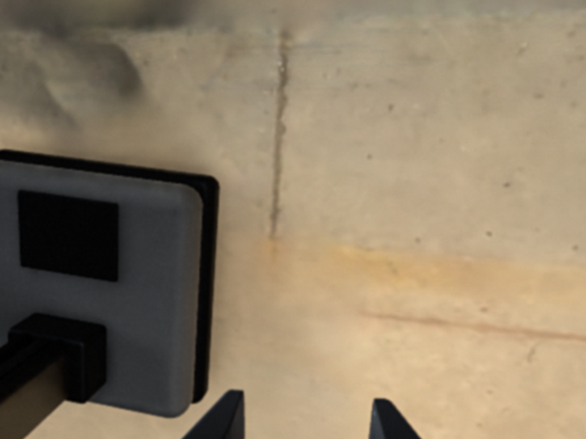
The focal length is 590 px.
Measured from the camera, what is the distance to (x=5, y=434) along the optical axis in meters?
0.873

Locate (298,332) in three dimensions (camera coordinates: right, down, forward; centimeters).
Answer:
(1.1, 24.2, 124.7)

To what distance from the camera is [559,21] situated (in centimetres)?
102.0

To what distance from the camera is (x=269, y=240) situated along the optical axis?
1211 mm

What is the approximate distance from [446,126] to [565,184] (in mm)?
238

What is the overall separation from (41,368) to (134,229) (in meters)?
0.280

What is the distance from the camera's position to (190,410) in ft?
4.417

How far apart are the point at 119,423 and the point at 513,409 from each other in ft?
2.948

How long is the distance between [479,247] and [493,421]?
0.378m

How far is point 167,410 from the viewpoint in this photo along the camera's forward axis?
1.125 meters

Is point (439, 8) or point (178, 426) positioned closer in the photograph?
point (439, 8)

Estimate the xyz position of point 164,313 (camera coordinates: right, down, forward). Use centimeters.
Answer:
(-23.8, 17.5, 107.4)

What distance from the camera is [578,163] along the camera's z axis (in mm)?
1065

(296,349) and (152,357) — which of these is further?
(296,349)

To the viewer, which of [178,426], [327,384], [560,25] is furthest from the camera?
[178,426]

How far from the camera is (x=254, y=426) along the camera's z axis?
1.323 metres

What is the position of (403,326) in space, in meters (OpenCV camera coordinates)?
(0.225, 0.221, 1.200)

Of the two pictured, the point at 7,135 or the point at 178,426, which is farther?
the point at 178,426

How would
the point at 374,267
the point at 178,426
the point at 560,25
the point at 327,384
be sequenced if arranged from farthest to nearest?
the point at 178,426 → the point at 327,384 → the point at 374,267 → the point at 560,25

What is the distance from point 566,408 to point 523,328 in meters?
0.192

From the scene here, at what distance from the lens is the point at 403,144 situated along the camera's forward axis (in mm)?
1116

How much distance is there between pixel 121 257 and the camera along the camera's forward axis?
3.490 ft

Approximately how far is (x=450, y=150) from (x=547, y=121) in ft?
0.563
